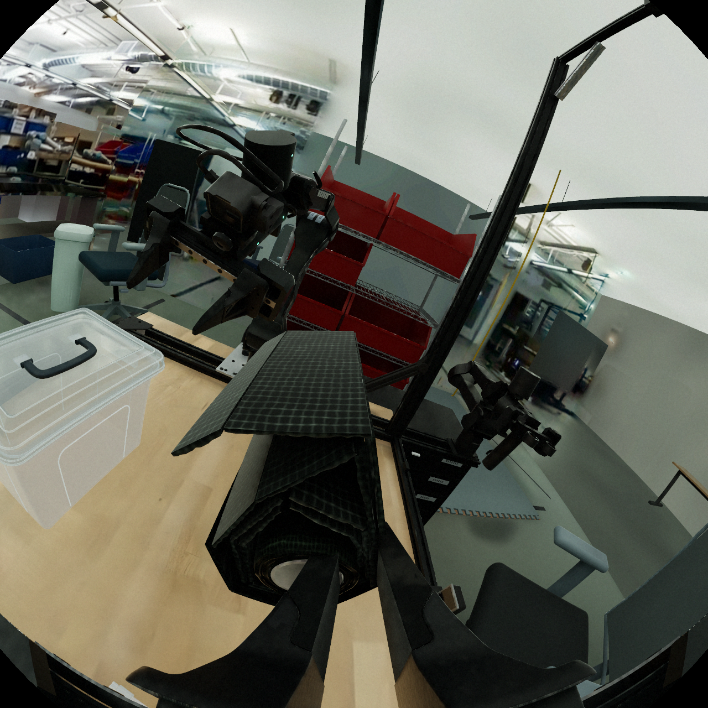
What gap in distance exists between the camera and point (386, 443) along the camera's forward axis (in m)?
0.73

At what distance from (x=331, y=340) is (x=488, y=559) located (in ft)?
6.12

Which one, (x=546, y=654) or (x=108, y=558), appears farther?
(x=546, y=654)

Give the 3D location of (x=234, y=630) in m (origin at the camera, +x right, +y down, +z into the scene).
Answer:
(-0.128, 0.298, 0.233)

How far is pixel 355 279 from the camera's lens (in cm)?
188.9

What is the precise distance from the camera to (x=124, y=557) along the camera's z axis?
24.3cm

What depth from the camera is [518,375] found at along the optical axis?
64.9cm

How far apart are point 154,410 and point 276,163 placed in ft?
1.50

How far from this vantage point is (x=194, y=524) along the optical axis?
1.111 feet

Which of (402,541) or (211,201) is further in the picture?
(402,541)

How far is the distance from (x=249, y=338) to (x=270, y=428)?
1.950 ft

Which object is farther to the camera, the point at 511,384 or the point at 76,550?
the point at 511,384

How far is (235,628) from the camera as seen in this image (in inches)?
9.27

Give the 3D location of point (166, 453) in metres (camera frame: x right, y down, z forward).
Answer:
(-0.292, 0.156, 0.420)

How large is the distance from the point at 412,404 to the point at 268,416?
2.153 feet

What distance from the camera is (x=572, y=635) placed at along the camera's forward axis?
0.52 meters

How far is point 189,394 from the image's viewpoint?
1.891 ft
